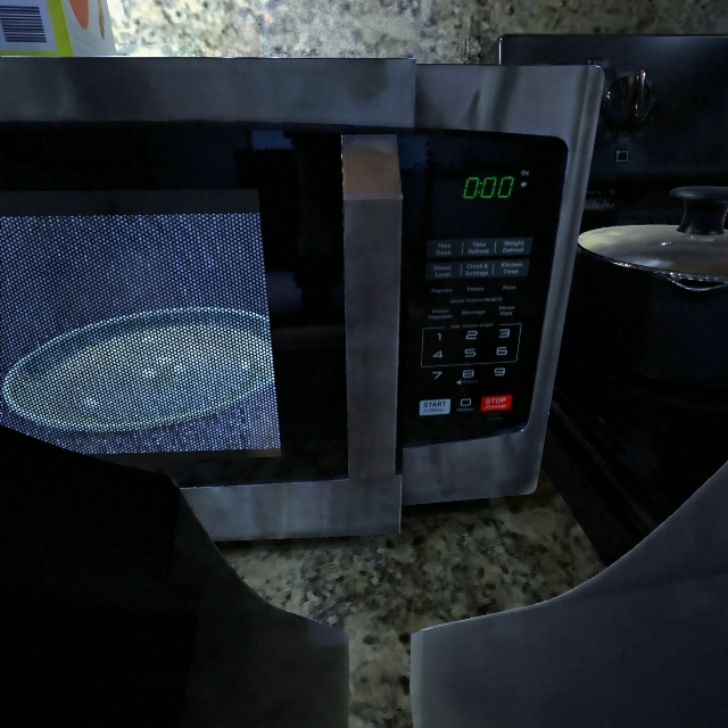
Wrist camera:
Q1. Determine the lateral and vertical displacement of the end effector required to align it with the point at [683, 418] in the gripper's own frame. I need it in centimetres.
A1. 24.3 right, then 6.4 down

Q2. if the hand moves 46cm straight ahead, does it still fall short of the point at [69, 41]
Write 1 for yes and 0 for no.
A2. 0

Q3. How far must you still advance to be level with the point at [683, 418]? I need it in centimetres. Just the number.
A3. 30.3

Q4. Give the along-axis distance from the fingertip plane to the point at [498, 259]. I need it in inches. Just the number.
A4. 8.7

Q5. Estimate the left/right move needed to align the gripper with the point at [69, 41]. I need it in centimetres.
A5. 15.9 left

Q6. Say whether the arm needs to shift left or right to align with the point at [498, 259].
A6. right

